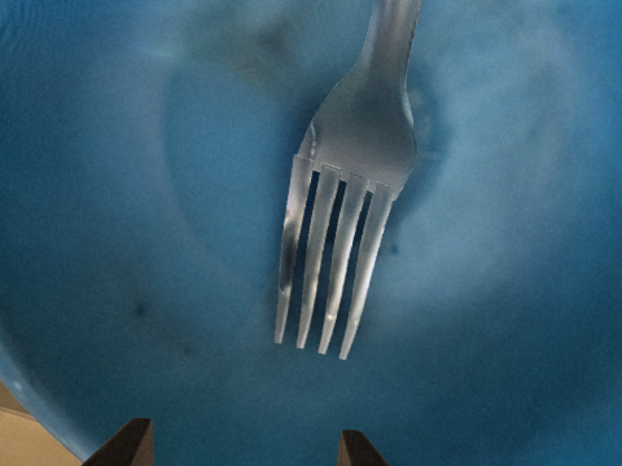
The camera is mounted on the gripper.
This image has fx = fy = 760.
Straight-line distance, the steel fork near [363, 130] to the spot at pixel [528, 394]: 3 inches.
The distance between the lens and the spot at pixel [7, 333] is 6 inches.
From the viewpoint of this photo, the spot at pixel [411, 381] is 7 inches away.
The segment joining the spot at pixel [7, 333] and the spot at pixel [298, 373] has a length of 3 inches.
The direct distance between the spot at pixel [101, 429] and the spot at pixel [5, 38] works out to 3 inches.
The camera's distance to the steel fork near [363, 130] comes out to 6 inches.
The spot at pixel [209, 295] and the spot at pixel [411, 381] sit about 2 inches from each other.
